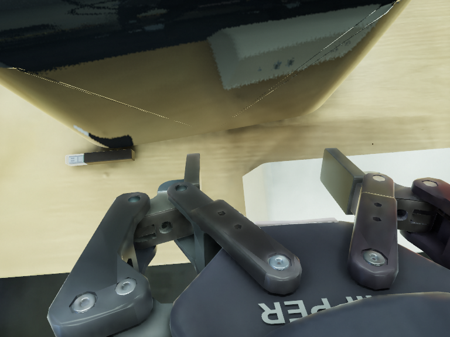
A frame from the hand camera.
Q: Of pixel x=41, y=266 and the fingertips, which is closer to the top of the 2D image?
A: the fingertips
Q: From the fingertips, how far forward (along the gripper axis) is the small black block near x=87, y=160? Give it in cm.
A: 8.8cm
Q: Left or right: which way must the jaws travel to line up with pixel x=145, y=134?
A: left
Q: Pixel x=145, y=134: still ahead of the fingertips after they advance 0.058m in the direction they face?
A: yes
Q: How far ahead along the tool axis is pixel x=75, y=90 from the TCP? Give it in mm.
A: 6mm
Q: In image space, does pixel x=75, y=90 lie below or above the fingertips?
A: above
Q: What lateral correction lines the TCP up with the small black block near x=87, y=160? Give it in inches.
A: left by 5.5in
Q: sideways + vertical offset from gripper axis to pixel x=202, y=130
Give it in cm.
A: left by 3.6cm; down by 1.2cm
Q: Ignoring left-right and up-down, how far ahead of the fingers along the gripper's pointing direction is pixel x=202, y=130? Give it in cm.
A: 9.1cm
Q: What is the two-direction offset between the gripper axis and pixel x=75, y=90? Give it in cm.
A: left by 10.1cm; up by 4.1cm
